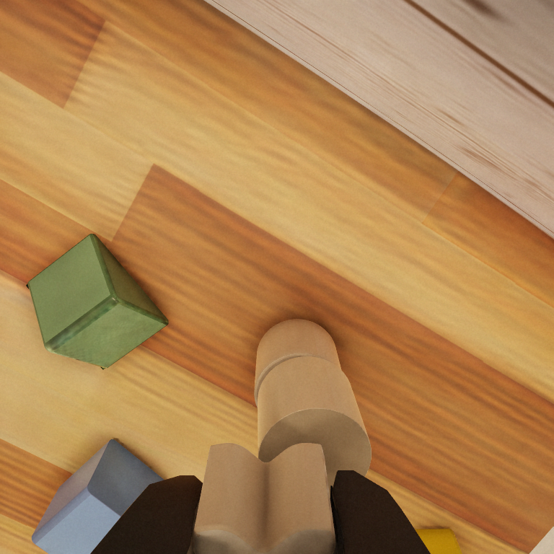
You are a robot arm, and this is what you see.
Relative to the camera, the green block @ (x=89, y=325) sits at a depth of 173mm.
From the viewpoint of this photo, the plain wooden block @ (x=274, y=353) is 169mm away.
The distance between the lens and the spot at pixel (x=61, y=213) is 182mm.
Seen from the camera, the spot at pixel (x=151, y=159) lies at a depth of 176mm.
